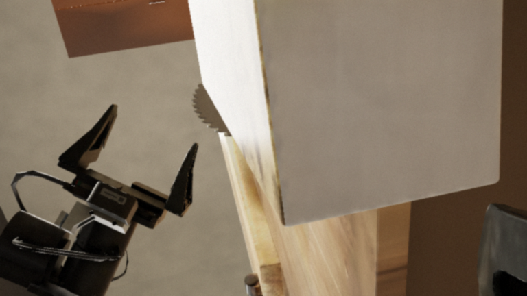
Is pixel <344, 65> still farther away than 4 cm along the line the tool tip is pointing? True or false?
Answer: false
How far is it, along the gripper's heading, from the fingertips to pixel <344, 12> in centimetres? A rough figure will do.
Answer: 2
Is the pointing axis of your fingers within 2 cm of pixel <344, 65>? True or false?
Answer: false
